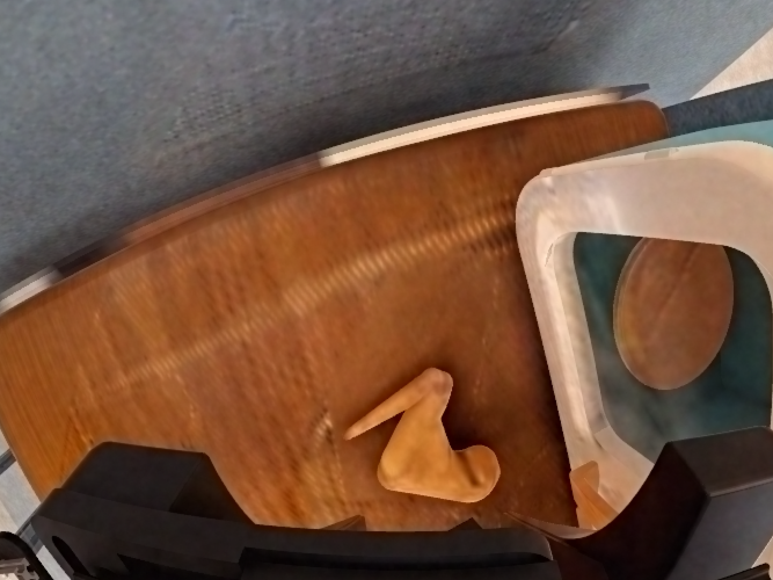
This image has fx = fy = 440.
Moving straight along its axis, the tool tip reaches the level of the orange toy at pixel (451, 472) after 34 mm.
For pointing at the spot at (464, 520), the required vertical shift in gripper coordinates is down.
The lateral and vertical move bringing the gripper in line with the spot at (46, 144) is 129 mm to the left and 140 mm up.
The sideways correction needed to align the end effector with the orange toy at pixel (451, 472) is 8 mm to the right.
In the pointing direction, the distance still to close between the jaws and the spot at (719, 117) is 86 mm.
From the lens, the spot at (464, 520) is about 213 mm away.
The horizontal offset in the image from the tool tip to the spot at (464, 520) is 17 mm to the right.
